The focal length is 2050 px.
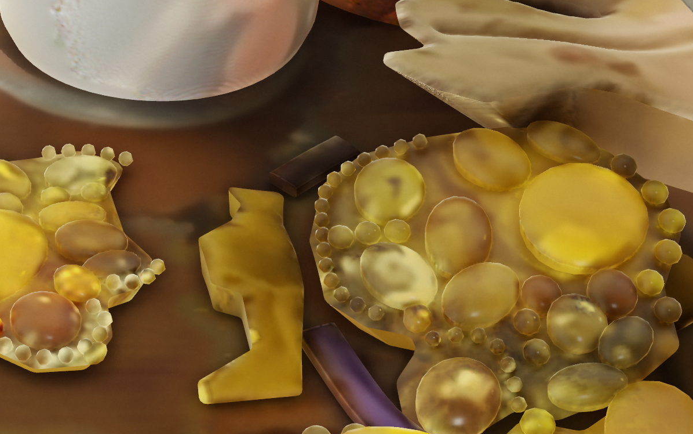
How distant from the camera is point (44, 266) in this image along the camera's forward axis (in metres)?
0.412

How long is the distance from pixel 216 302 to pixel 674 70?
107 mm

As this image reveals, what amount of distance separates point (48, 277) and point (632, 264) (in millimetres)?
116

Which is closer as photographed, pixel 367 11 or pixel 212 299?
pixel 212 299

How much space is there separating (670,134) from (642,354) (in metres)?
0.058

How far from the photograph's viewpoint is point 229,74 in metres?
0.460

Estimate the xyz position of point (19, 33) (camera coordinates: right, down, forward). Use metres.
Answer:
(-0.074, -0.041, 0.464)

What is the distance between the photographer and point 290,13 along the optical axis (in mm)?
461

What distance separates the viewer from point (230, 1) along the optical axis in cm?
44.5

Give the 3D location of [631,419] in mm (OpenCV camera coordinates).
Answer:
(53, 37, 380)

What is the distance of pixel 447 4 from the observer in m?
0.468

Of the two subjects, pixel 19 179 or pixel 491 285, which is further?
pixel 19 179

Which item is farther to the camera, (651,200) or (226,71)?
(226,71)

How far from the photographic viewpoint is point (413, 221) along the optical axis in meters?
0.417

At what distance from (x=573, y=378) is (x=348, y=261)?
53mm

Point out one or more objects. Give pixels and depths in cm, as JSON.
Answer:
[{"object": "beaded applique", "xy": [60, 217], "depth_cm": 42.1}, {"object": "yellow scrap", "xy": [263, 293], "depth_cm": 40.6}]

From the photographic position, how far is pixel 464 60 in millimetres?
434

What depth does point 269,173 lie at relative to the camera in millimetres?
445
